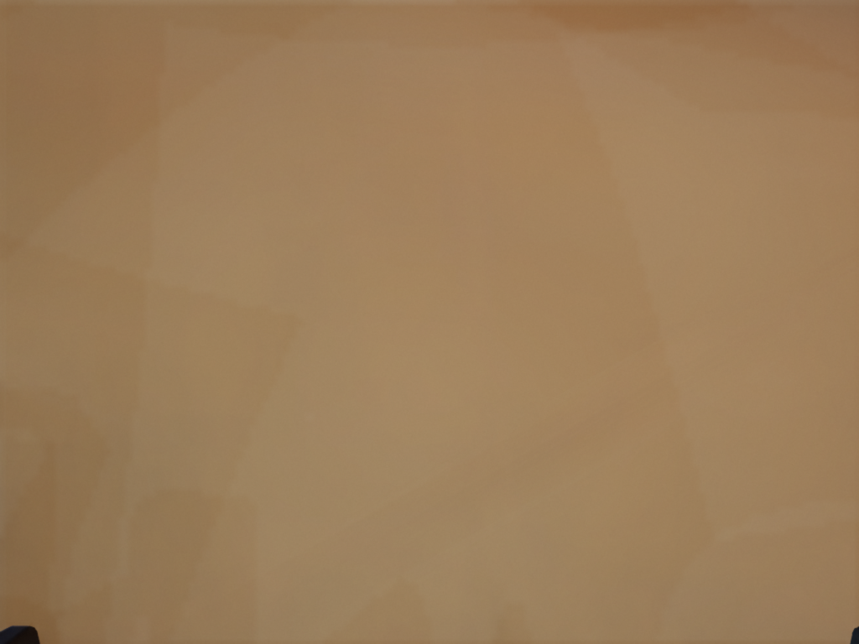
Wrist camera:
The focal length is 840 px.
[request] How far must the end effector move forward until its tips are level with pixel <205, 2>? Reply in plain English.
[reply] Moving straight along its axis, the tool tip reaches the level of pixel <205, 2> after 12.3 in.
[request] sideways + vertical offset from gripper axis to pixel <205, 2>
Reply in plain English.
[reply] In the wrist camera view, aligning the jaws with pixel <205, 2> takes a move of 4.1 in left and 2.7 in up.
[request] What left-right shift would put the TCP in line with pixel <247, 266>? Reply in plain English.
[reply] The side-to-side move that centers the gripper on pixel <247, 266> is 2.6 in left.
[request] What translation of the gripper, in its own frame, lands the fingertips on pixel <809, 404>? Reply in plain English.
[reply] The hand-frame displacement from the fingertips to pixel <809, 404> is 5.0 in right, 2.2 in down and 6.9 in forward.
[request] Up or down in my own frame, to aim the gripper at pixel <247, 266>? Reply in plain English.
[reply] In the gripper's own frame, the vertical direction toward pixel <247, 266> is down.
